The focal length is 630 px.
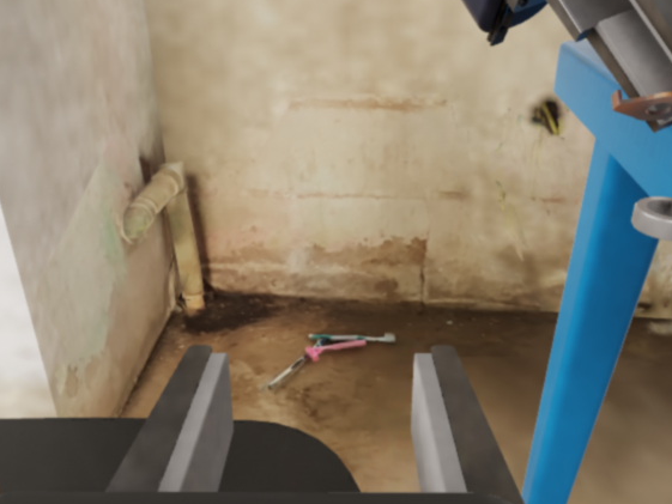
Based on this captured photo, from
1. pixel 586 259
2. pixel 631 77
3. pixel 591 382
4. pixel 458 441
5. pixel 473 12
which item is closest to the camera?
pixel 458 441

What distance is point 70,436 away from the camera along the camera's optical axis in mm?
627

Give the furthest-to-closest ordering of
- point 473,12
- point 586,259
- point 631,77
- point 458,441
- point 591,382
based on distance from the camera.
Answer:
point 591,382 > point 586,259 > point 473,12 > point 631,77 > point 458,441

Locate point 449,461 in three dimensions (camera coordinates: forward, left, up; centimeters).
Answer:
(8.6, -1.6, -2.9)

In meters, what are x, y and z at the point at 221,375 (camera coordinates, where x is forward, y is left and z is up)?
(0.108, 0.020, -0.021)

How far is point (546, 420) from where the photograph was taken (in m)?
0.719

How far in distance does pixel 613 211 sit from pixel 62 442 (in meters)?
0.572

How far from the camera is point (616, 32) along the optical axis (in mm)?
246

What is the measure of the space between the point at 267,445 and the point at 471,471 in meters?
0.559

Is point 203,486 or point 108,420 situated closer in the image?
point 203,486

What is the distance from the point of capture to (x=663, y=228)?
0.208 m

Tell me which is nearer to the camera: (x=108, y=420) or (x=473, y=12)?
(x=473, y=12)

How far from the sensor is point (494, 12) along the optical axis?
0.304 metres

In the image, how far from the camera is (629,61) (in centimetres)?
24.2

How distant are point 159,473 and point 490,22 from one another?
0.943 ft

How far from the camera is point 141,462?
0.282 ft

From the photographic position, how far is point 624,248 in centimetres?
58.9

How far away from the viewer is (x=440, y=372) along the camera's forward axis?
107 mm

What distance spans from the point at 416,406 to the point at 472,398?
0.015 meters

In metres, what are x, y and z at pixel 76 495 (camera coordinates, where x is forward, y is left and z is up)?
(0.024, 0.010, -0.009)

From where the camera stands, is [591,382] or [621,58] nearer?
[621,58]
